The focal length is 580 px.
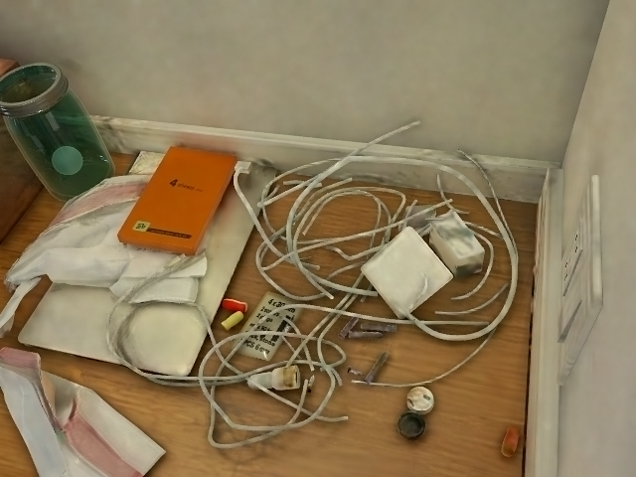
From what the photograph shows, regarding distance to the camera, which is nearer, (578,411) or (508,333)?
(578,411)

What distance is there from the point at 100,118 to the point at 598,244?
0.67 metres

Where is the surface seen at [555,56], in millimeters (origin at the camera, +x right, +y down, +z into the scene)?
(232, -178, 568)

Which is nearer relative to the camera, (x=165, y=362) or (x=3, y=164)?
(x=165, y=362)

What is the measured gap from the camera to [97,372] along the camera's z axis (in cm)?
62.5

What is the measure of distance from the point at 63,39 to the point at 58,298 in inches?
12.82

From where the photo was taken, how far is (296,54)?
0.65 m

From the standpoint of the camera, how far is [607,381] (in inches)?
13.62

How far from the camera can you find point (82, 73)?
76.7 centimetres

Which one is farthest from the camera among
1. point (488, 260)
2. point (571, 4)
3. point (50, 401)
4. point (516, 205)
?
point (516, 205)

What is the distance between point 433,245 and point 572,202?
163 millimetres

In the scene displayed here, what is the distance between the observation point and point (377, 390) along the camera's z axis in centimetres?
57.6

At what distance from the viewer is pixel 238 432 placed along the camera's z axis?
1.852ft

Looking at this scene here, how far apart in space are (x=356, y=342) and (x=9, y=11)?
585 millimetres

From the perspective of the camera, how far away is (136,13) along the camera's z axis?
0.67 m

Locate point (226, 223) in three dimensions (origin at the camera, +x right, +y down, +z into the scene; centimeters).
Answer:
(-11.4, -1.9, 72.2)

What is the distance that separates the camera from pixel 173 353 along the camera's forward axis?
613mm
